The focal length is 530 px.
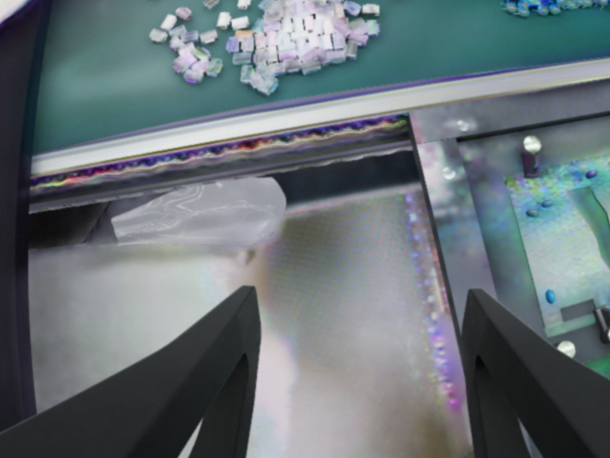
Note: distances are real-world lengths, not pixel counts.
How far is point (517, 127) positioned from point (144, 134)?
19.3 cm

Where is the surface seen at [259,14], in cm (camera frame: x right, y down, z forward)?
(-2.7, -11.8, 27.7)

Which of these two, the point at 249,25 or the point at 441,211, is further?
the point at 249,25

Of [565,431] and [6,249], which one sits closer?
[565,431]

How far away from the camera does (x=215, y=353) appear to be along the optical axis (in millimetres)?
82

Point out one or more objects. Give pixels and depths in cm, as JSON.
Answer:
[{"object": "conveyor workbench", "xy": [509, 84], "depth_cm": 25.3}]

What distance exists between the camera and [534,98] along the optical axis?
251mm

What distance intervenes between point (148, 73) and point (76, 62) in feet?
0.166

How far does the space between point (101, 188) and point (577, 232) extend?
257 mm

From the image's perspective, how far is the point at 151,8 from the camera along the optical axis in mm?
286

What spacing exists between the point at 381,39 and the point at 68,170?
0.604 feet

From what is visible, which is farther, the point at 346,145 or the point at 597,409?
the point at 346,145

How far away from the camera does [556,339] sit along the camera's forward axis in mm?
227

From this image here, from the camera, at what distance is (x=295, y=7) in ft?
0.889

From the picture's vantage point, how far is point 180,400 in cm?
6.7

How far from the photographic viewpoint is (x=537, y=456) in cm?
21.5

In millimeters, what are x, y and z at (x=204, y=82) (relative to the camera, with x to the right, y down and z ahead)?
(-54, -76, 268)

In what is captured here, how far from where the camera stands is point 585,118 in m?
0.250
